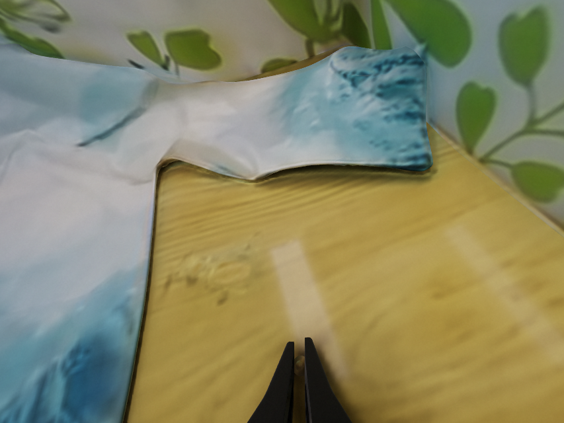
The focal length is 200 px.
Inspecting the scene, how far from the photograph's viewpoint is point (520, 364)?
8.7 cm

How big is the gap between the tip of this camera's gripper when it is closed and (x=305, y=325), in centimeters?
1.6

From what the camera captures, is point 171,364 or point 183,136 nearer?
point 171,364

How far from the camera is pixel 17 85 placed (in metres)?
0.231

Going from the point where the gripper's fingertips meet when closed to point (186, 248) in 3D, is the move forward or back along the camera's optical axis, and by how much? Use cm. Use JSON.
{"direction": "forward", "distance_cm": 6.2}

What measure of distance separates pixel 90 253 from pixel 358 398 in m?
0.208

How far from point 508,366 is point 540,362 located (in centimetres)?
1.5

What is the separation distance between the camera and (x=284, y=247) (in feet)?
0.481

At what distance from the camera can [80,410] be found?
4.58 inches

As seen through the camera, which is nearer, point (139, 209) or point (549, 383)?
point (549, 383)

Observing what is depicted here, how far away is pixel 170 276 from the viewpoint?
155 millimetres

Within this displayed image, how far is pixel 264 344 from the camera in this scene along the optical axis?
118 millimetres

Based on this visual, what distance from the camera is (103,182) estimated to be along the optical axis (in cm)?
22.1

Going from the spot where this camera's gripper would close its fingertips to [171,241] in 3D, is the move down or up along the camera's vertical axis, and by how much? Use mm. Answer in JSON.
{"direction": "up", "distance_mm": 46}

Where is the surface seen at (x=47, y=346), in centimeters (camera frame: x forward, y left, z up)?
(13.9, 13.9, -8.1)

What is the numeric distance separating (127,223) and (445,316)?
236mm

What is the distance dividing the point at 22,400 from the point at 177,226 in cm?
11.7

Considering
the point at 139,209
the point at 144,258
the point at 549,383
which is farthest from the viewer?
the point at 139,209

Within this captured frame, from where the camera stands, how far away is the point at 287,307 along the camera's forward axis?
126 millimetres

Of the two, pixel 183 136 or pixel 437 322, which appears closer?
pixel 437 322

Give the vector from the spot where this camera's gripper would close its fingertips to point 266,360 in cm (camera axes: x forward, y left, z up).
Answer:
(1.1, 1.7, -1.3)

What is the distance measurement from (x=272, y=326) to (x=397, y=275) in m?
0.082

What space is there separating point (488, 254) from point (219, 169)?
21.1 centimetres

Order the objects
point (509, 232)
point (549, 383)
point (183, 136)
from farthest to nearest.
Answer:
point (183, 136)
point (509, 232)
point (549, 383)

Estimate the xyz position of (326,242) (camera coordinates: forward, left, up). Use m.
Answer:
(0.141, -0.033, -0.022)

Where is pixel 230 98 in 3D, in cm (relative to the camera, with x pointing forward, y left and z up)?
(22.6, 5.3, 12.2)

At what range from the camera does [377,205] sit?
0.147 metres
